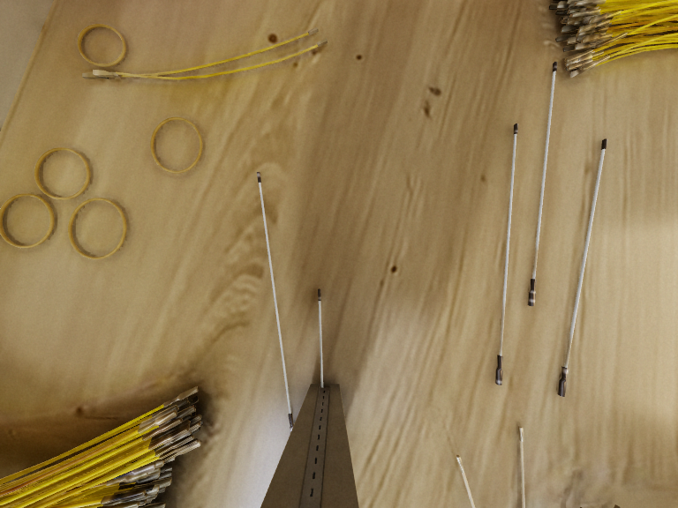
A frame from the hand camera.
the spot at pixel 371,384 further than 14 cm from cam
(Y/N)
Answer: N
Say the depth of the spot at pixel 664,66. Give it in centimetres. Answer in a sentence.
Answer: The depth is 11 cm.
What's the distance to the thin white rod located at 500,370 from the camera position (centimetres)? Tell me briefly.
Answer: Depth: 9 cm.
